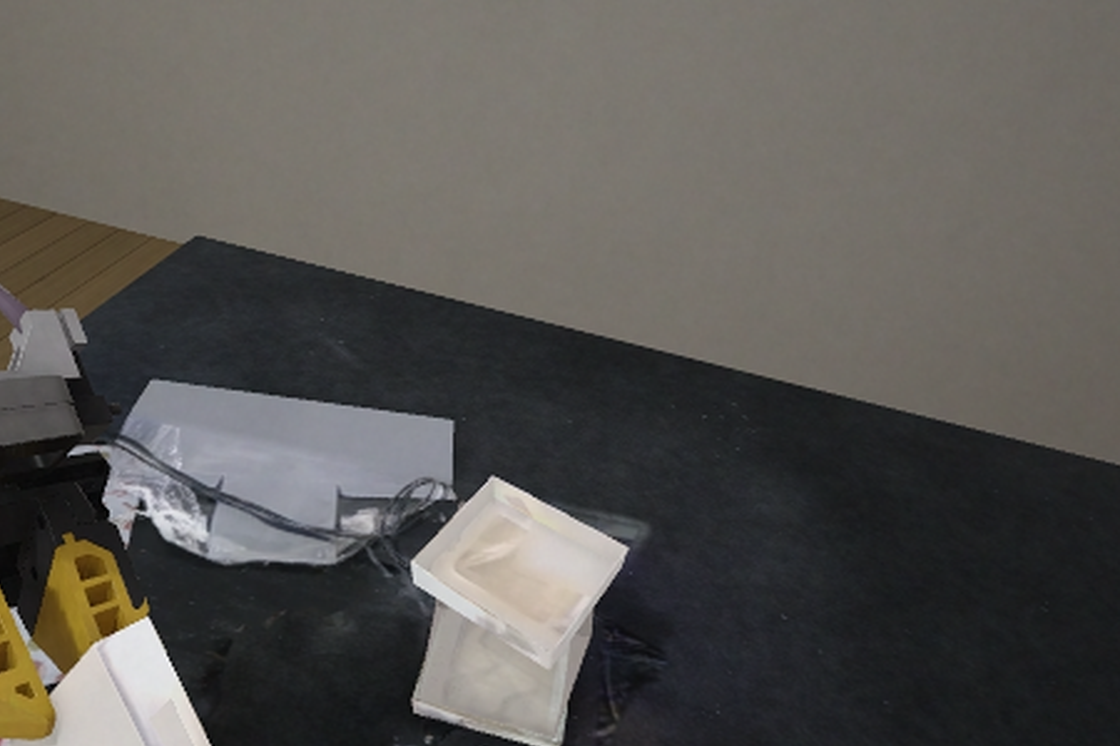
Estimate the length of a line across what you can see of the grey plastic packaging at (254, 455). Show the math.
Real span ≈ 29.7 cm
Endpoints: (117, 437), (452, 483)
Span in the image = √((452 - 117)² + (483 - 437)²) = 338 px
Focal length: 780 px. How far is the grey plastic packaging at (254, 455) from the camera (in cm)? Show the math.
Distance from the camera = focal length · real span / span in the image = 780 · 29.7 / 338 = 68.5 cm
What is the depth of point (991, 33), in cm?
157.7
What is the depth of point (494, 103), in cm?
191.1
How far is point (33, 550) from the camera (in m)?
0.314
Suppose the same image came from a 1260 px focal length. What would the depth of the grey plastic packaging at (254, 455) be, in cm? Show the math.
Distance from the camera = focal length · real span / span in the image = 1260 · 29.7 / 338 = 110.7 cm
